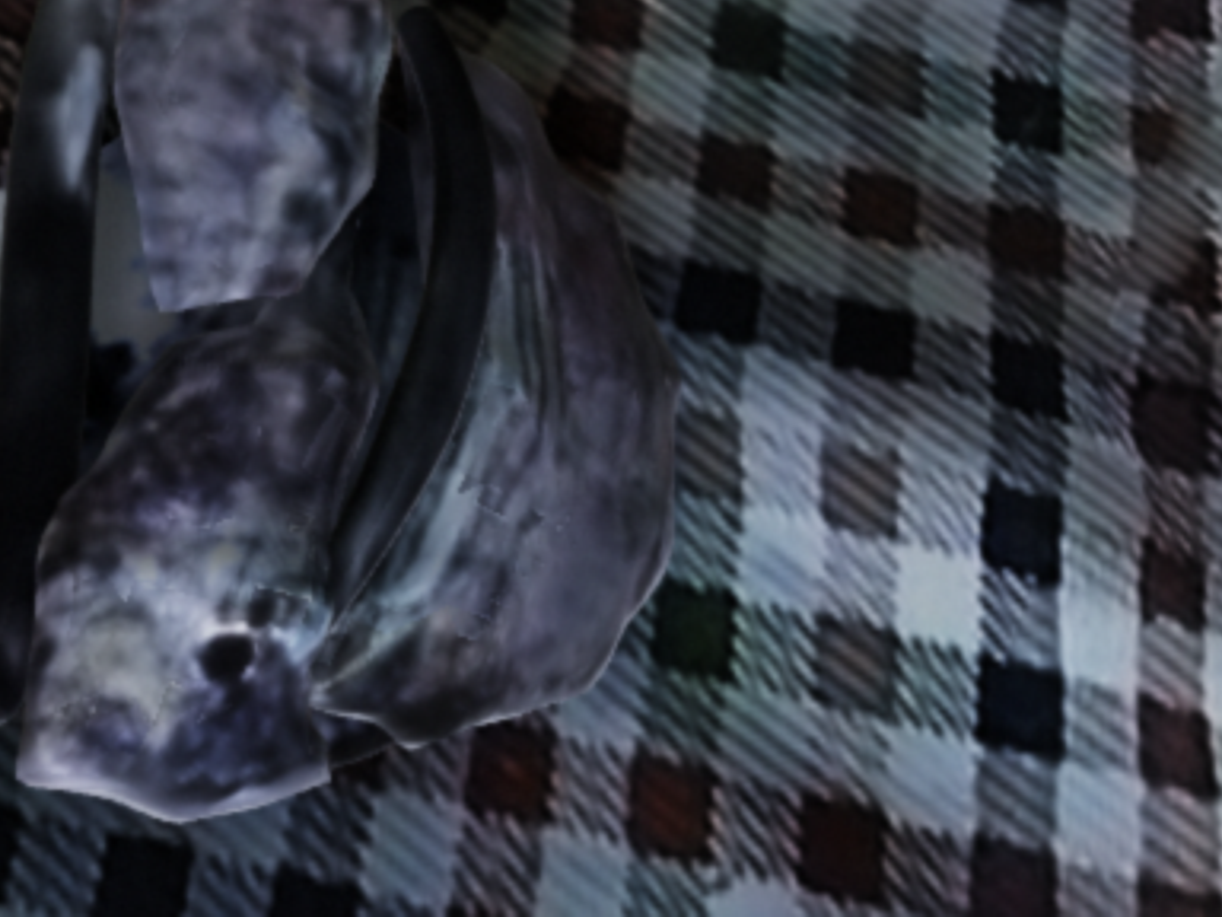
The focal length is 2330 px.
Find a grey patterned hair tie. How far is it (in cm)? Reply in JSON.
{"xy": [192, 358], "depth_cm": 16.7}
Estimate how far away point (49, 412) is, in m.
0.163
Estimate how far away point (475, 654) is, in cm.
16.2
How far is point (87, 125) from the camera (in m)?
0.175
